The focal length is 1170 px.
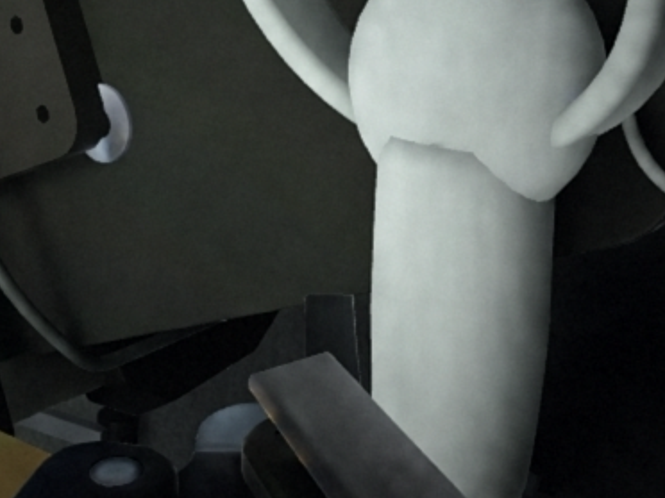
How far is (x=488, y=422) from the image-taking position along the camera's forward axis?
0.221 m

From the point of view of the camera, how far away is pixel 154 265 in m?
0.326

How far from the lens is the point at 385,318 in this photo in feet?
0.734

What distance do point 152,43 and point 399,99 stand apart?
0.117 m

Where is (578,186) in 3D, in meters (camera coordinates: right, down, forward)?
(0.052, -0.013, 0.246)

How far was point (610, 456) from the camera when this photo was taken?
4.088ft

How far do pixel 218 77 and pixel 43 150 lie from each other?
5.9 cm

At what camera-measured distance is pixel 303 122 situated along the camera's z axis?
0.285 m

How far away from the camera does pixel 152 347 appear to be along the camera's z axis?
37.0cm

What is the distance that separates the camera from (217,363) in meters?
0.410

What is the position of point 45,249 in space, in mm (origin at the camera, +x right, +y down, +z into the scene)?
(-86, 0, 351)

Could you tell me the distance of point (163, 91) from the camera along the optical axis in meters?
0.309

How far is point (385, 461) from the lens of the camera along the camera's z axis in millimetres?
103

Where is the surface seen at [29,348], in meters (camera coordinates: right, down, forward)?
(-0.094, 0.031, 0.366)

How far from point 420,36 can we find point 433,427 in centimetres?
7.4
